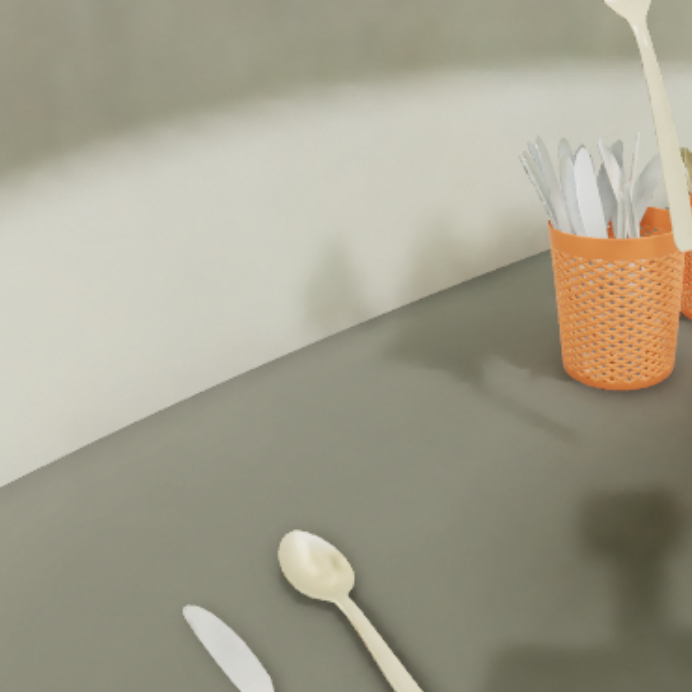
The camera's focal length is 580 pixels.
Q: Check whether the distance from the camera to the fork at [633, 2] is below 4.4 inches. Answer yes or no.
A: No.
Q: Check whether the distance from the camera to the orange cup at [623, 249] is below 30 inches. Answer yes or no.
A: Yes.
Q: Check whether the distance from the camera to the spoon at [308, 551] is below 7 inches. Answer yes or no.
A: No.
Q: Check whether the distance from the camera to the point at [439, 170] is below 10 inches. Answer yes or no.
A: No.
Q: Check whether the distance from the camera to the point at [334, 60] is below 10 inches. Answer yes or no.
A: No.
